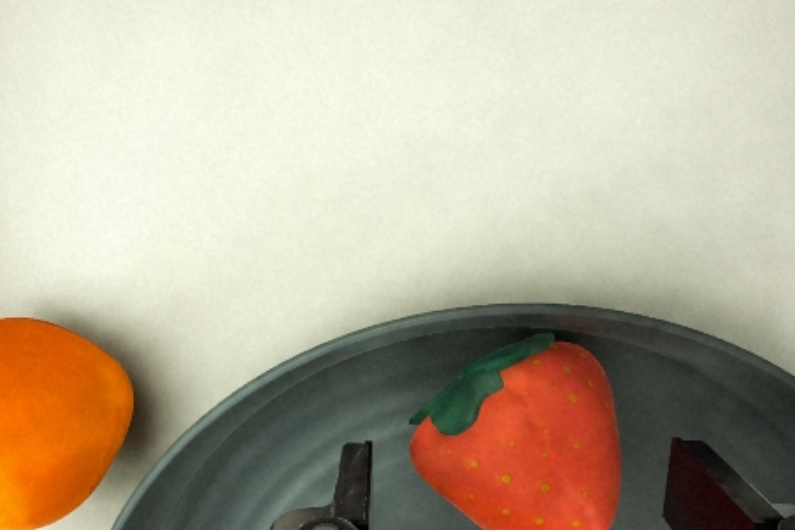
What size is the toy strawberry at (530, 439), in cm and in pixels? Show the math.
Physical size ~ 4.9 cm
Opposite edges: (461, 370), (612, 521)
Size in the image = sqrt((612 - 461)**2 + (521 - 370)**2) = 214 px
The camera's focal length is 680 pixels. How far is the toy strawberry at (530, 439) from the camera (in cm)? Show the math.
Distance from the camera = focal length * physical size / size in the image = 680 * 4.9 / 214 = 15.6 cm
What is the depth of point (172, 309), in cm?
20.2
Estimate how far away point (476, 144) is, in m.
0.185
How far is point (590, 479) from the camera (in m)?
0.154
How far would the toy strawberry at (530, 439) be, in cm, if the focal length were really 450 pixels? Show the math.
Distance from the camera = focal length * physical size / size in the image = 450 * 4.9 / 214 = 10.3 cm
